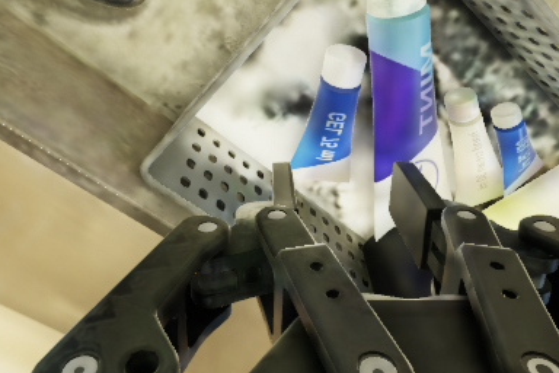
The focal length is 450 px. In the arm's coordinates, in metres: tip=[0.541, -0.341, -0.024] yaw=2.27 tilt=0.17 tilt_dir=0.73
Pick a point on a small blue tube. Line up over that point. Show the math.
Small blue tube: at (513, 162)
Spot straight below the gripper: (318, 116)
Offset right in the picture: about 0.105 m
Offset up in the picture: about -0.029 m
Picture right, in the arm's axes = (cos(yaw), sin(yaw)) = (cos(2.27), sin(2.27)) = (-0.644, 0.765)
Picture up, in the arm's axes = (-sin(yaw), cos(yaw)) = (-0.765, -0.644)
Move = offset right * picture right + offset up * picture up = 0.105 * (-0.644, 0.765) + (-0.029) * (-0.765, -0.644) = (-0.045, 0.099) m
Goal = tip + move = (0.541, -0.341) + (-0.045, 0.099) = (0.496, -0.242) m
Length of the move = sqrt((-0.045)^2 + 0.099^2) = 0.109 m
Lined up before moving (within 0.02 m)? 0.109 >= 0.02, so no
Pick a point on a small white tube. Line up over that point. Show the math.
Small white tube: at (469, 130)
Spot straight below the gripper: (318, 116)
Offset right in the picture: about 0.075 m
Offset up in the picture: about -0.007 m
Picture right, in the arm's axes = (cos(yaw), sin(yaw)) = (cos(2.27), sin(2.27)) = (-0.644, 0.765)
Picture up, in the arm's axes = (-sin(yaw), cos(yaw)) = (-0.765, -0.644)
Move = offset right * picture right + offset up * picture up = 0.075 * (-0.644, 0.765) + (-0.007) * (-0.765, -0.644) = (-0.043, 0.062) m
Goal = tip + move = (0.541, -0.341) + (-0.043, 0.062) = (0.498, -0.279) m
Length of the move = sqrt((-0.043)^2 + 0.062^2) = 0.075 m
Lined up before moving (within 0.02 m)? 0.075 >= 0.02, so no
